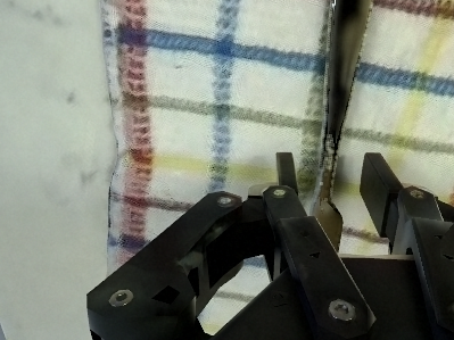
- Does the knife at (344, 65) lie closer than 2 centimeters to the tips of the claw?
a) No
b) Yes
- a) No
